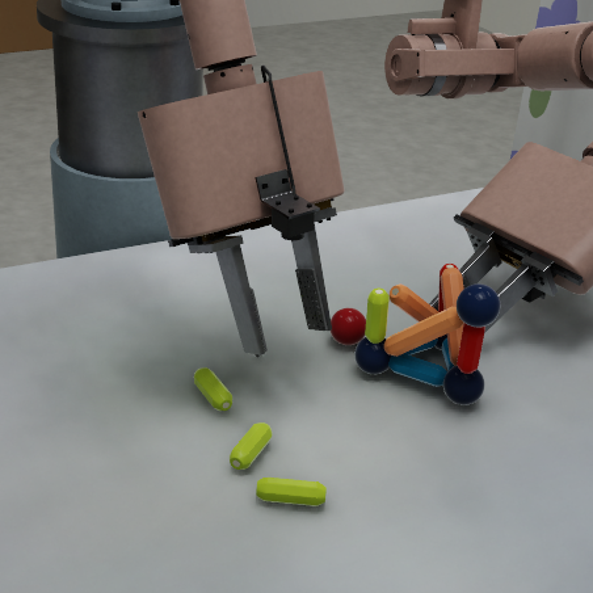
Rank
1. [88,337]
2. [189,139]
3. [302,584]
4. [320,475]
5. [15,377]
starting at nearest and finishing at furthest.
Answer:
[302,584] < [189,139] < [320,475] < [15,377] < [88,337]

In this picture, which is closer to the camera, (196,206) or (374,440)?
(196,206)

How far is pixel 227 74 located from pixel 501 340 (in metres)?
0.380

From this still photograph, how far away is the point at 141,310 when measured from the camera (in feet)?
3.305

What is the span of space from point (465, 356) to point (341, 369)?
0.392 feet

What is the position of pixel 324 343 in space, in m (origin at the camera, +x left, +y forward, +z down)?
(-0.025, 0.977, 0.042)

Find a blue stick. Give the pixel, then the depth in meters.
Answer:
[409,362], 0.912 meters

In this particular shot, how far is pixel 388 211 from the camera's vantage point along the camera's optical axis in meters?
1.231

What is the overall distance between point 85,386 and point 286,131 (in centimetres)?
27.5

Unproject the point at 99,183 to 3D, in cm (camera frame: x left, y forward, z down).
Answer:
(20.5, 111.6, -11.8)

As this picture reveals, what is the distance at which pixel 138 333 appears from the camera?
971mm

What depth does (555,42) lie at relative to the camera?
3.693 ft

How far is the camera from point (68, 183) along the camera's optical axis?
1.136 metres

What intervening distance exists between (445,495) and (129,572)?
0.244 metres

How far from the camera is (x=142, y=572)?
2.326ft

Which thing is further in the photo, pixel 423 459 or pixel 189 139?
pixel 423 459

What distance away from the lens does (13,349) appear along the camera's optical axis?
93.5cm

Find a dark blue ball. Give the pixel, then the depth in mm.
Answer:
[483, 311], 833 mm

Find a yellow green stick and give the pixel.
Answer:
[293,495]

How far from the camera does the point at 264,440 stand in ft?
2.702
